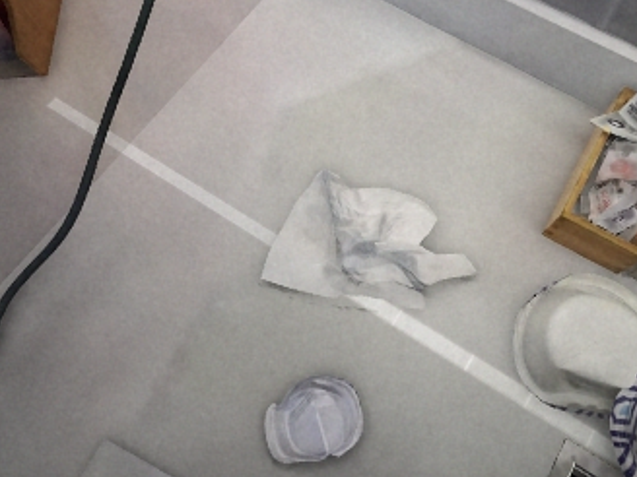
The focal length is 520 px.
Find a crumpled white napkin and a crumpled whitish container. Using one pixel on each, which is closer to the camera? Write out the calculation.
Crumpled white napkin: pixel (336, 220), depth ≈ 54.9 cm
Crumpled whitish container: pixel (333, 415), depth ≈ 49.0 cm
Compare the depths: 49.0 < 54.9
Closer to the camera: crumpled whitish container
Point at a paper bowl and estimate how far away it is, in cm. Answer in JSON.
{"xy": [583, 342], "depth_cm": 49.3}
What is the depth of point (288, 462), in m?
0.47
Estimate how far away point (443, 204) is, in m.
0.58
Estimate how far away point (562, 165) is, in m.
0.60
